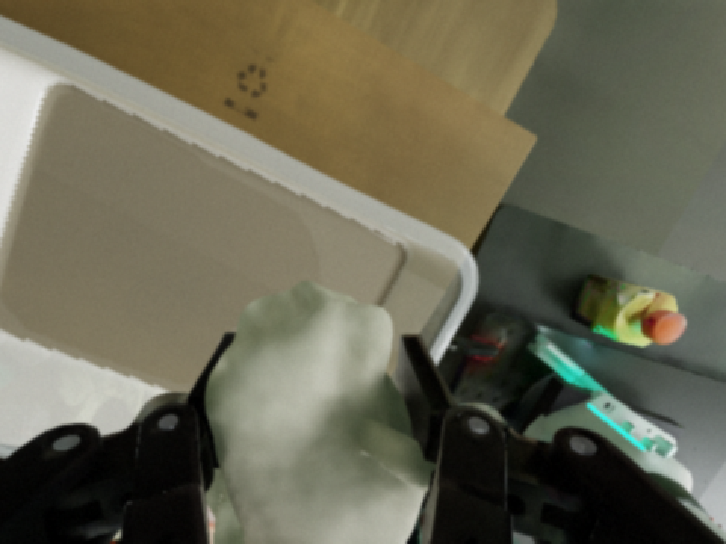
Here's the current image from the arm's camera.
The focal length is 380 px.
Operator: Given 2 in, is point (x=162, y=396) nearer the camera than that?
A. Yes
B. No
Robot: B
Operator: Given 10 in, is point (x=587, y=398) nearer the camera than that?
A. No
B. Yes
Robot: A
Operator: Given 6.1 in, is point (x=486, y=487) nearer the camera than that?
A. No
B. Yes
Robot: B
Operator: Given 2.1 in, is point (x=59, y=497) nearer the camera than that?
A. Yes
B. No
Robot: B
